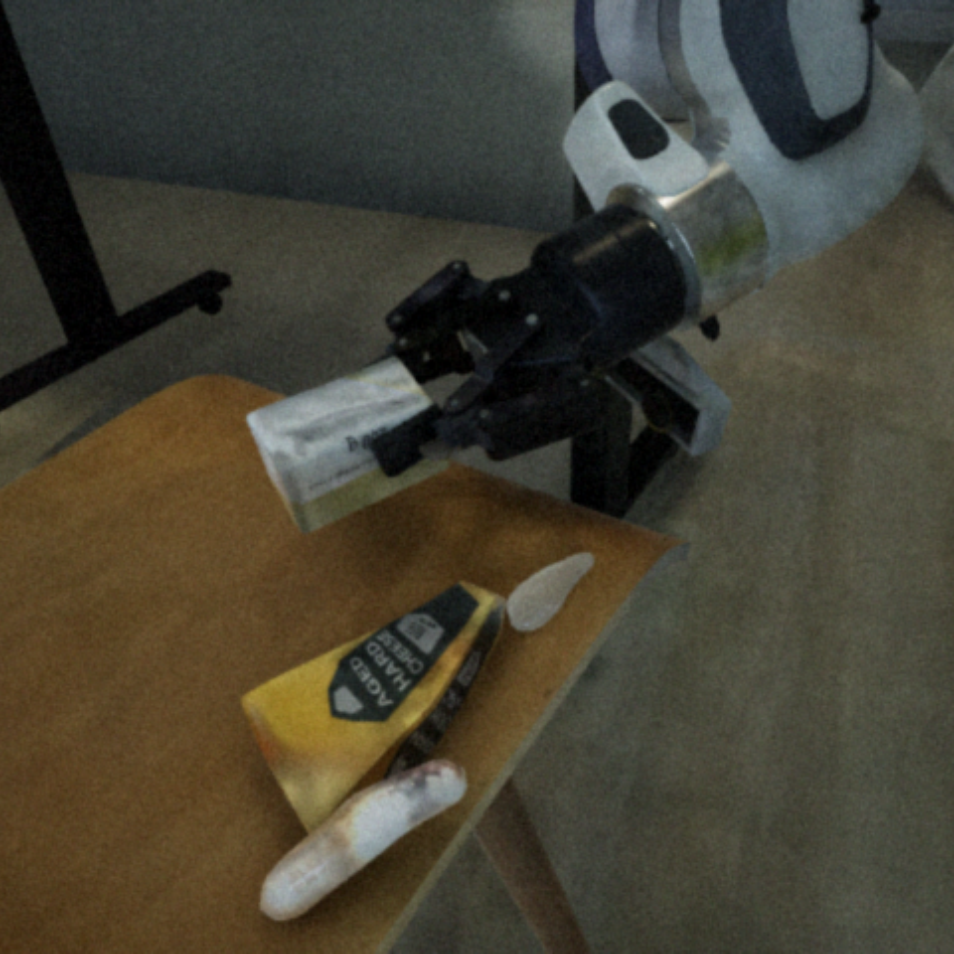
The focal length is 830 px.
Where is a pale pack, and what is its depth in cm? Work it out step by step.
Position in the image: (293, 438)
Edges: (270, 476), (413, 417)
Apparent size = sqrt((413 - 270)**2 + (476 - 417)**2) = 155 px
Real size ~ 7.1 cm
Depth = focal length * real size / apparent size = 830 * 7.1 / 155 = 38.0 cm
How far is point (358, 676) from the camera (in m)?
0.339
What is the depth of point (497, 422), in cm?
37.6
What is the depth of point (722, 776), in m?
0.980
